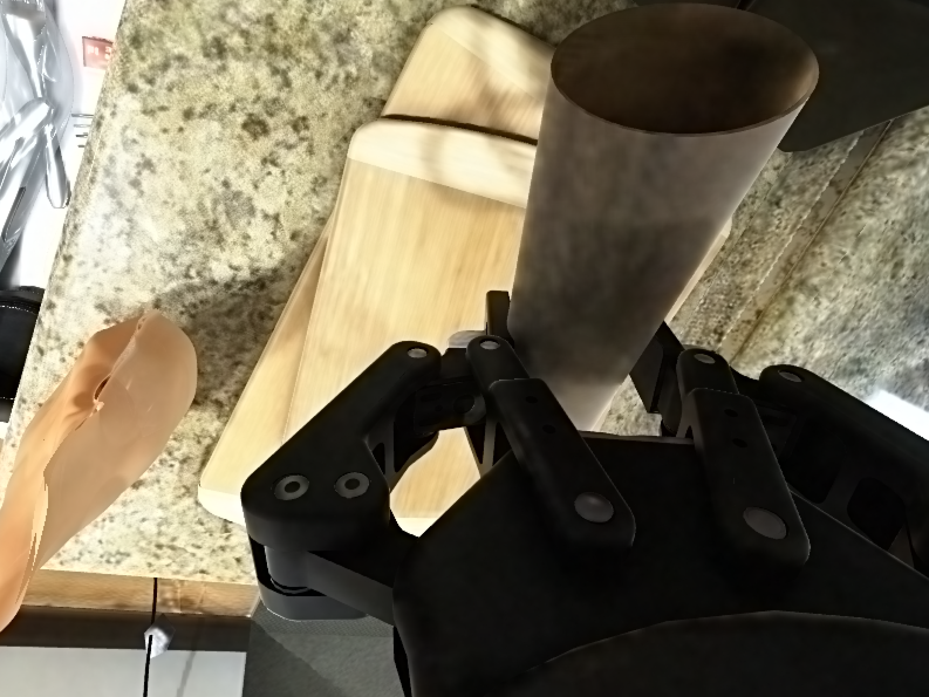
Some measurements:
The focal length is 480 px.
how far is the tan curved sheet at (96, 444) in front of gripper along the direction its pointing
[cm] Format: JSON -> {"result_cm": 0.9}
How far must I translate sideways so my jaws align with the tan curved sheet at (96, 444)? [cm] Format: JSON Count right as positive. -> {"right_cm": -20.3}
